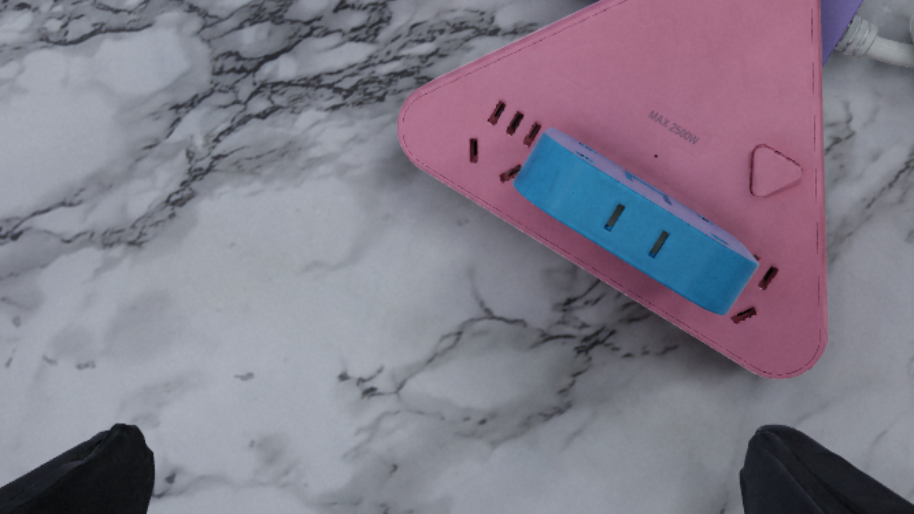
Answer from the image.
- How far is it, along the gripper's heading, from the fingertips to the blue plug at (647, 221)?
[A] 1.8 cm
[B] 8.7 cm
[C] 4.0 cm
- [B] 8.7 cm
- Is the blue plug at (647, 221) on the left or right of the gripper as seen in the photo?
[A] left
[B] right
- [B] right
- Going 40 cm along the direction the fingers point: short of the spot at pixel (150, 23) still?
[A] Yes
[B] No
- [B] No
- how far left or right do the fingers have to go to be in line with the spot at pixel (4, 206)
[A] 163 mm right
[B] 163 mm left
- [B] 163 mm left
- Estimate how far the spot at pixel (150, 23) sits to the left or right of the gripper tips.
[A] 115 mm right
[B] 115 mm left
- [B] 115 mm left
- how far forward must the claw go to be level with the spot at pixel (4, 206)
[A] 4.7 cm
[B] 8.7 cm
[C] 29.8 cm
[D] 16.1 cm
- [D] 16.1 cm
